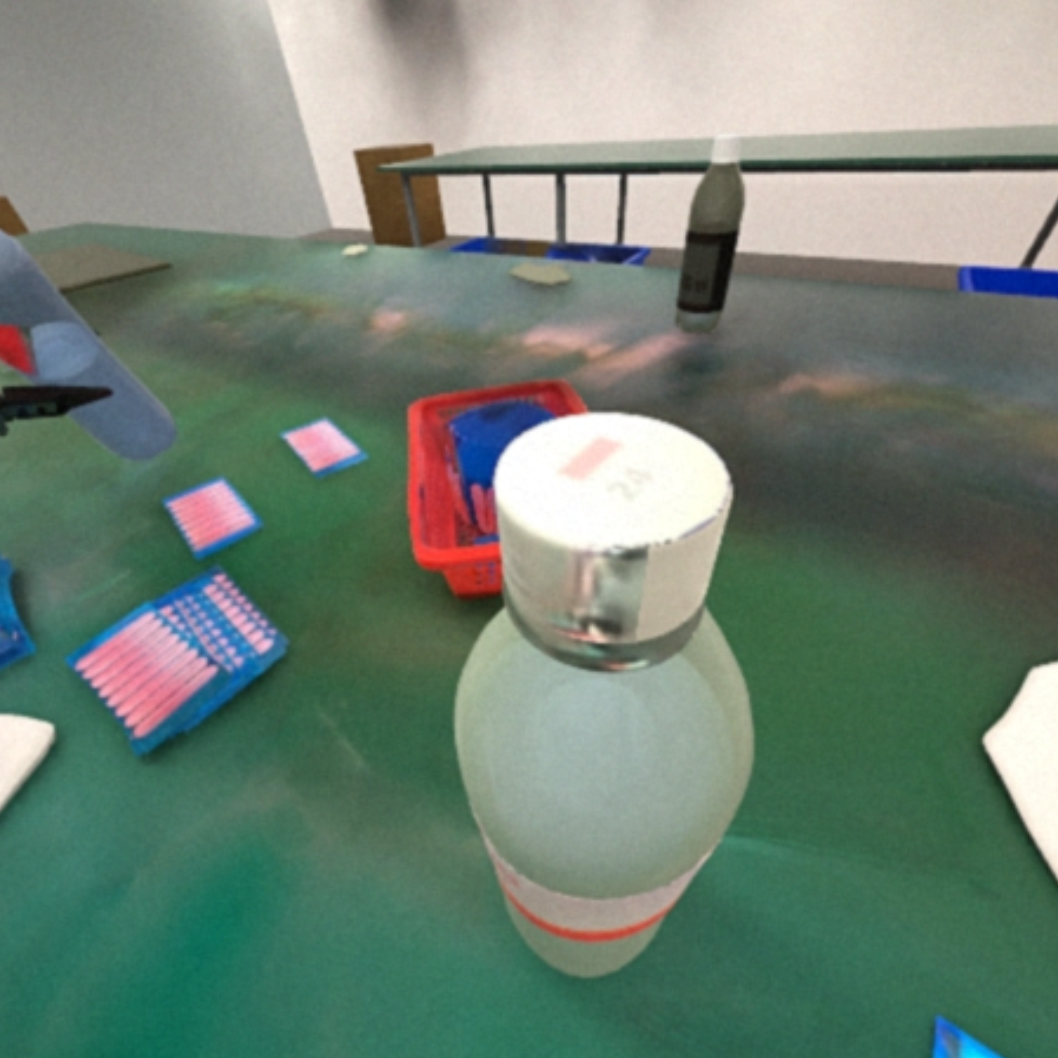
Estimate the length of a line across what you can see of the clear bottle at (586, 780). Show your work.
Real size ≈ 5.2 cm
Edges: (459, 766), (742, 799)
Size in the image = √((742 - 459)² + (799 - 766)²) = 285 px
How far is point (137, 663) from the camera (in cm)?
30.9
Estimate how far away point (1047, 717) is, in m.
0.25
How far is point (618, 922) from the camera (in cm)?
11.2
